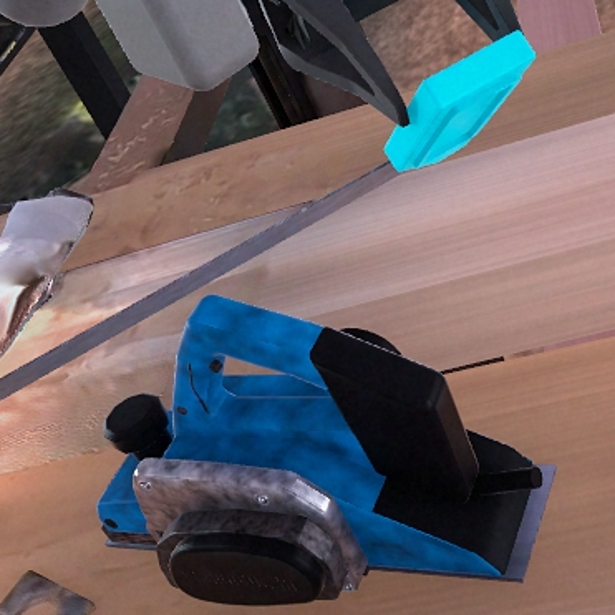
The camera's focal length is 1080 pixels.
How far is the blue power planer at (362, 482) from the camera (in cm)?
62.9
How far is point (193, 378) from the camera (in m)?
0.58
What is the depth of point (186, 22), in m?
1.09
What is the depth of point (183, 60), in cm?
110.4
